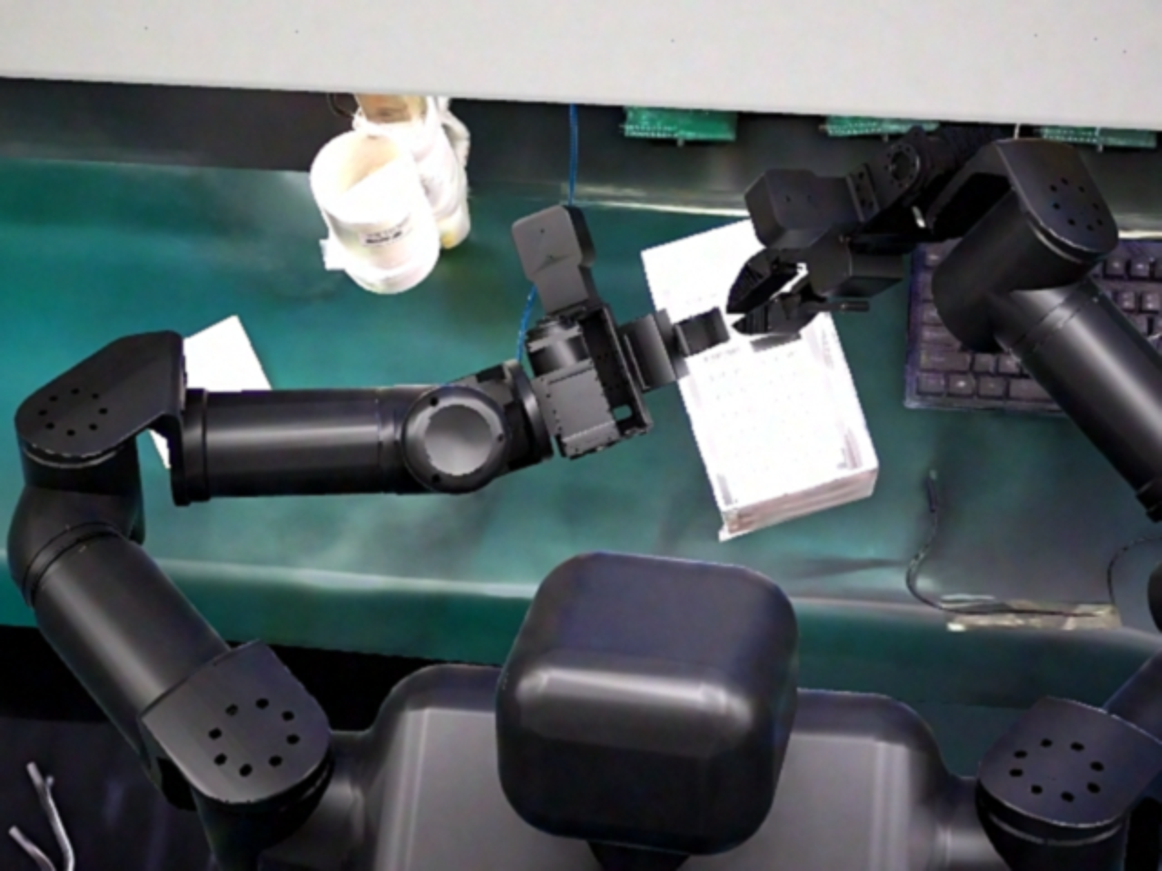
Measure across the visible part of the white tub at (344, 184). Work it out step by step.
Physical size ≈ 7.3 cm
Opposite edges: (328, 227), (423, 195)
Size in the image = √((423 - 328)² + (227 - 195)²) = 100 px
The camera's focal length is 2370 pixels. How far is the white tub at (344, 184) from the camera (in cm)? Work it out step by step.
Distance from the camera = focal length × physical size / size in the image = 2370 × 7.3 / 100 = 173.0 cm
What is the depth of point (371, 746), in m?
1.384
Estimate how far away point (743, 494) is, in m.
1.836
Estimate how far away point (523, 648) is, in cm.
123.4
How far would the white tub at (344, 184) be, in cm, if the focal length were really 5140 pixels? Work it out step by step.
Distance from the camera = focal length × physical size / size in the image = 5140 × 7.3 / 100 = 375.2 cm
